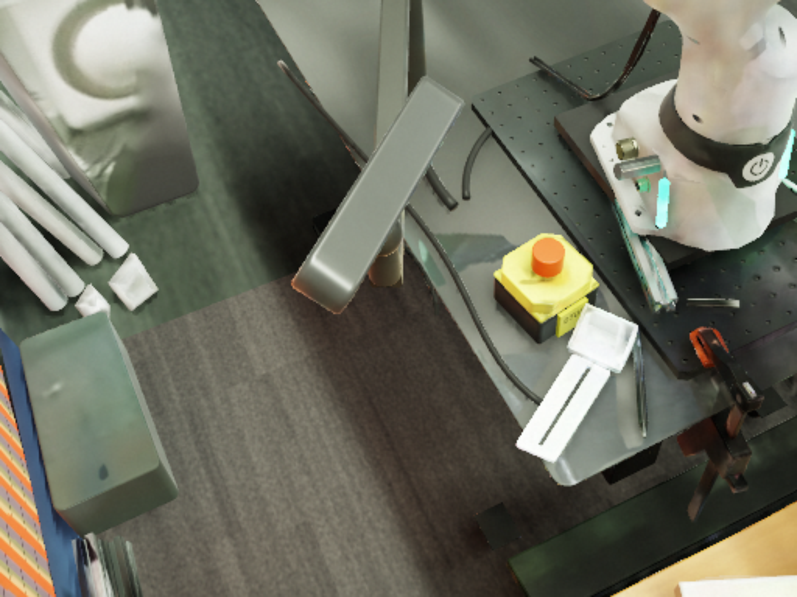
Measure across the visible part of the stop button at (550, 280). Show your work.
Actual size ≈ 9.7 cm
Opposite edges: (512, 317), (580, 253)
Apparent size = √((580 − 512)² + (317 − 253)²) = 93 px
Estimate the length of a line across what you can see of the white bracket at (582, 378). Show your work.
Actual size ≈ 16.4 cm
Opposite edges: (543, 458), (614, 315)
Apparent size = √((614 − 543)² + (458 − 315)²) = 160 px
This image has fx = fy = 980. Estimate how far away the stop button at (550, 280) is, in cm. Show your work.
Depth = focal length × actual size ÷ apparent size = 980 × 9.7 ÷ 93 = 102.2 cm
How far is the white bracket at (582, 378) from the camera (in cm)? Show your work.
Depth = focal length × actual size ÷ apparent size = 980 × 16.4 ÷ 160 = 100.4 cm
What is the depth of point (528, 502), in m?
1.67
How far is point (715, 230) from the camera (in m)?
1.00
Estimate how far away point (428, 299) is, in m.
1.94
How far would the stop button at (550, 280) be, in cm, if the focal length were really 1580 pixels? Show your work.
Depth = focal length × actual size ÷ apparent size = 1580 × 9.7 ÷ 93 = 164.8 cm
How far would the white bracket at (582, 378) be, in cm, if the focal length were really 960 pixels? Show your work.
Depth = focal length × actual size ÷ apparent size = 960 × 16.4 ÷ 160 = 98.4 cm
